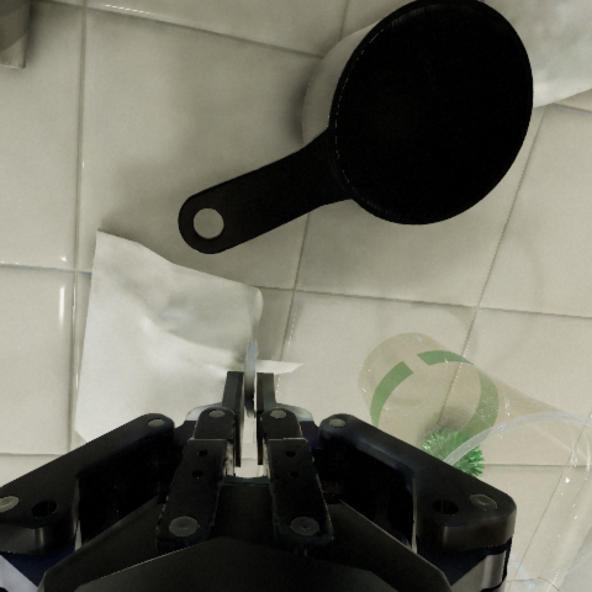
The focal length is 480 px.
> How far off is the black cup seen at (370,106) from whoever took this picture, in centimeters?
Depth: 23 cm.
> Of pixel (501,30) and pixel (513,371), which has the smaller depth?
Pixel (501,30) is closer to the camera.
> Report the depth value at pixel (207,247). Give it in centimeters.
Pixel (207,247) sits about 18 cm away.
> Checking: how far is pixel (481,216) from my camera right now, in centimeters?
About 27 cm.
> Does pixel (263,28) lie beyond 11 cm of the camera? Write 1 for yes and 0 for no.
1
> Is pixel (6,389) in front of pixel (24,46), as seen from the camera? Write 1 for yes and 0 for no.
0
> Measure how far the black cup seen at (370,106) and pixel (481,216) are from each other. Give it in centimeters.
It comes to 9 cm.
